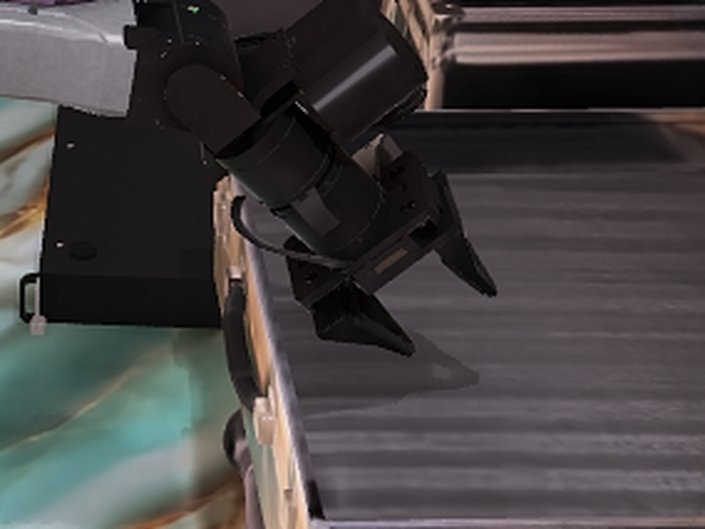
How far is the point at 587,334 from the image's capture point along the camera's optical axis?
77.09 inches

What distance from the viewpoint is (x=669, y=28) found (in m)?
2.162

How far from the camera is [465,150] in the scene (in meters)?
2.136

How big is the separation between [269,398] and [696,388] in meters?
0.286

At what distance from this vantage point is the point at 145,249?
2284mm

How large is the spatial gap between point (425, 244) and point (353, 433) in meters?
0.148

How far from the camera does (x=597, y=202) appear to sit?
83.47 inches

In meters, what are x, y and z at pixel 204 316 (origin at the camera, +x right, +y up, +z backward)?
(-0.114, -0.040, -2.267)

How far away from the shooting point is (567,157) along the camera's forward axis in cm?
215.1

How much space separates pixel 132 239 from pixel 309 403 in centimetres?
47.0

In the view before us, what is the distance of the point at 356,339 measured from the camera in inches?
70.76

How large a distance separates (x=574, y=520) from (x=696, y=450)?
18.6cm

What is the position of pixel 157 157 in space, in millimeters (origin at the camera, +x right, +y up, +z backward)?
(-160, 87, -2417)

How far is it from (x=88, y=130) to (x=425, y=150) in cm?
42.1

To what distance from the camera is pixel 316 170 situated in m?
1.724

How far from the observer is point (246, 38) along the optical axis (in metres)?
1.749

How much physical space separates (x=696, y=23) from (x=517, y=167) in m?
0.171

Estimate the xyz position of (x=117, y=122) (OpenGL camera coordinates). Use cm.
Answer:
(-19.6, 11.8, -246.6)
